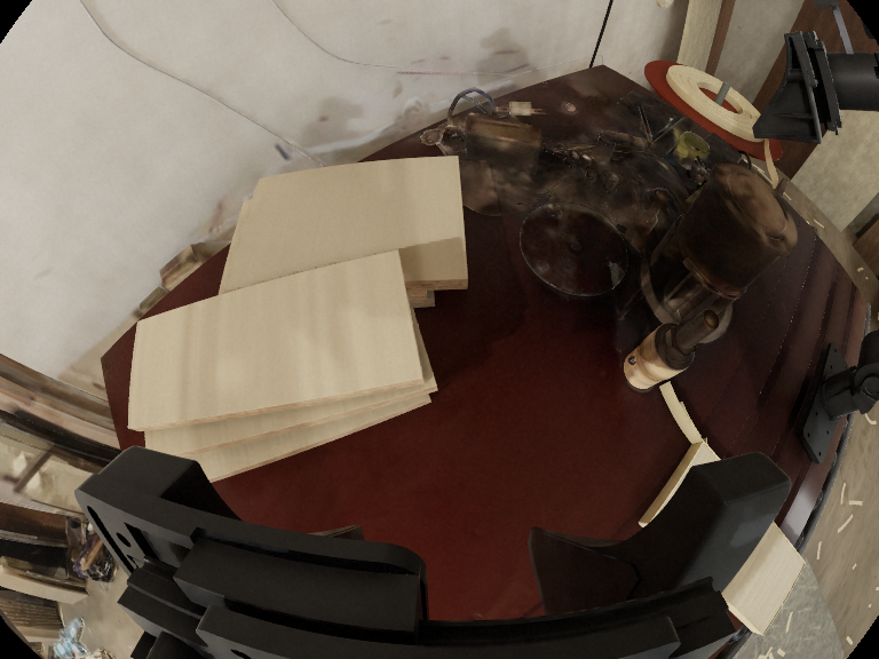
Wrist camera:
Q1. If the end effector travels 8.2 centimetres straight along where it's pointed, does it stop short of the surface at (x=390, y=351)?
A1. Yes

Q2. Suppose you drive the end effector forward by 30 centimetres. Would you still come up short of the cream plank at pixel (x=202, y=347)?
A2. No

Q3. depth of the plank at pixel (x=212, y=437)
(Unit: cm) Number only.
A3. 24.8

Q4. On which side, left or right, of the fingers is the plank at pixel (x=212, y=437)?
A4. left

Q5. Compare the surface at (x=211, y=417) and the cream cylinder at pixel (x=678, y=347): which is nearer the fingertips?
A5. surface at (x=211, y=417)

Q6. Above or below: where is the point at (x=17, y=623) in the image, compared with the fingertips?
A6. Below

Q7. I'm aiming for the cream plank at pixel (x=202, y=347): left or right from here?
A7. left

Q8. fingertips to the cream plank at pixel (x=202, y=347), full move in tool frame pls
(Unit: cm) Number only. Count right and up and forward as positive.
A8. [-20.9, 3.6, 13.2]

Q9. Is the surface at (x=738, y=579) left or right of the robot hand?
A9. right

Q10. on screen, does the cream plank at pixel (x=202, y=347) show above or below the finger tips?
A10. Above

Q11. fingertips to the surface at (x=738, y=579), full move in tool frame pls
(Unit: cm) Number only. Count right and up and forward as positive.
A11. [32.9, -20.6, 4.1]

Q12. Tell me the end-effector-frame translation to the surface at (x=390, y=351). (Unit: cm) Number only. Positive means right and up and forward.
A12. [-4.1, 3.8, 13.0]

